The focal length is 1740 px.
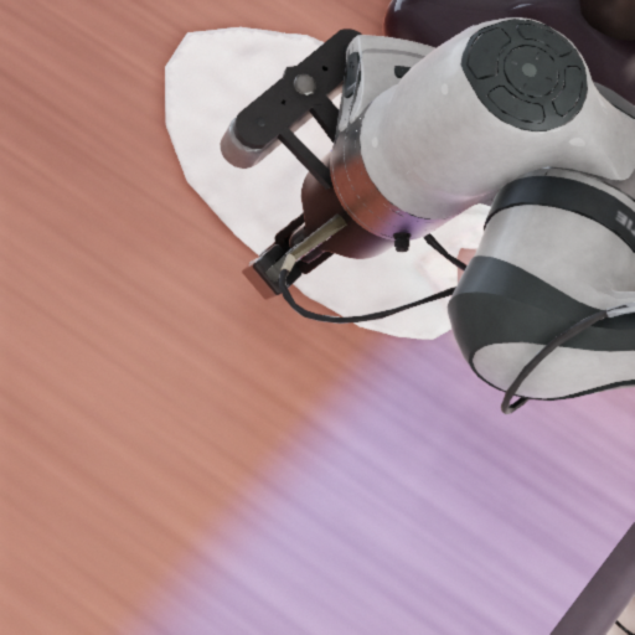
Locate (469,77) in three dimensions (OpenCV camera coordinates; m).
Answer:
(0.082, -0.130, 0.944)

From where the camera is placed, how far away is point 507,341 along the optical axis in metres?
0.963

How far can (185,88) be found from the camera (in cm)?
136.6

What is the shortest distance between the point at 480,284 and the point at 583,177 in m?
0.087

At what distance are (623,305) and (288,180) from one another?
0.442 m

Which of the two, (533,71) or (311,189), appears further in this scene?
(311,189)

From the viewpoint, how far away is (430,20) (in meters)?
1.382

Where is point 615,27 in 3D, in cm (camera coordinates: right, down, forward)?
(22.8, -22.1, 133.0)

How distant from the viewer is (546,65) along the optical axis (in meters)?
0.953

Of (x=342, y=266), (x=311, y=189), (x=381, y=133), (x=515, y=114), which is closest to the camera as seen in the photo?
(x=515, y=114)

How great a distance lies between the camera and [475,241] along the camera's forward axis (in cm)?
131.4

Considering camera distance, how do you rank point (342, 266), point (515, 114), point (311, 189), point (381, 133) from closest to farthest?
point (515, 114) → point (381, 133) → point (311, 189) → point (342, 266)

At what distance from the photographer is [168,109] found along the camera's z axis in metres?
1.353

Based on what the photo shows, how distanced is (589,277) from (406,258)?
34.4 centimetres

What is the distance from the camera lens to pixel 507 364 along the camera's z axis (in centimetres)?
97.5

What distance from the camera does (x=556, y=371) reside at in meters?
0.970

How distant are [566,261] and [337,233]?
0.198 metres

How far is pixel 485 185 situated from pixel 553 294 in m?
0.083

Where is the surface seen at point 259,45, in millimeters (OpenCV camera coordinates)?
(-46, -218, 1398)

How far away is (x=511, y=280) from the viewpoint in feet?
3.162

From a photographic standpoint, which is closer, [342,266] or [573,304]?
[573,304]

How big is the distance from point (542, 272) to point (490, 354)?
0.055 m

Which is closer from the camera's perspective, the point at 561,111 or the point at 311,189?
the point at 561,111
